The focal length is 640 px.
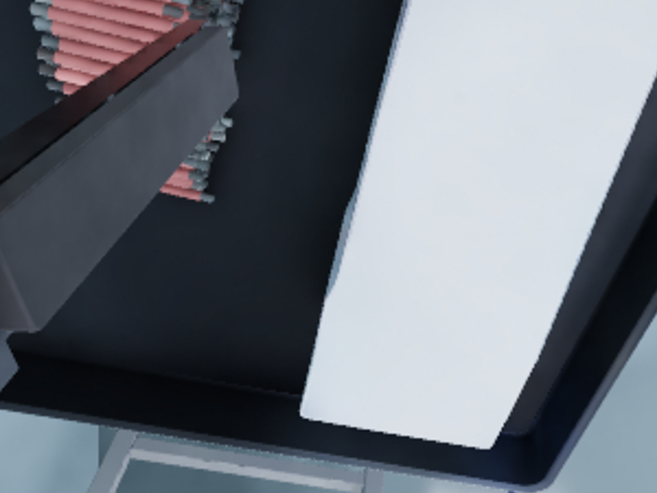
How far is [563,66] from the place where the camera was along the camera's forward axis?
0.150m

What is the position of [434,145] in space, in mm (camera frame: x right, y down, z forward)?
(29, -27, 169)

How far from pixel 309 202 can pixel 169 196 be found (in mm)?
53

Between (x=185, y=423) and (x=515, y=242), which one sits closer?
(x=515, y=242)

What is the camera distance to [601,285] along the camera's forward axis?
10.18 inches

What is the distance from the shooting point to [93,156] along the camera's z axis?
6.7 centimetres

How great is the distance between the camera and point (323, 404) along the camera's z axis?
0.235 meters

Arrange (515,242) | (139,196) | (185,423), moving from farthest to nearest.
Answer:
(185,423)
(515,242)
(139,196)

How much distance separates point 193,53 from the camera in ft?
0.287

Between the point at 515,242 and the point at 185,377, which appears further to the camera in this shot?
the point at 185,377

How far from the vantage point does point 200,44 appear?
0.090 metres

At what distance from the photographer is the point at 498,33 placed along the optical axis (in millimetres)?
148

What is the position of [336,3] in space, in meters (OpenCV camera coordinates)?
(0.003, -0.080, 0.205)

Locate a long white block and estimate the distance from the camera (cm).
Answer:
[428,327], 20.8 cm

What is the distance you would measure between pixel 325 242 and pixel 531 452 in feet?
0.495

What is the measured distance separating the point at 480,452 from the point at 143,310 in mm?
169

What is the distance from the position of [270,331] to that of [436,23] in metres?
0.180

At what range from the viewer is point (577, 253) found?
0.183 m
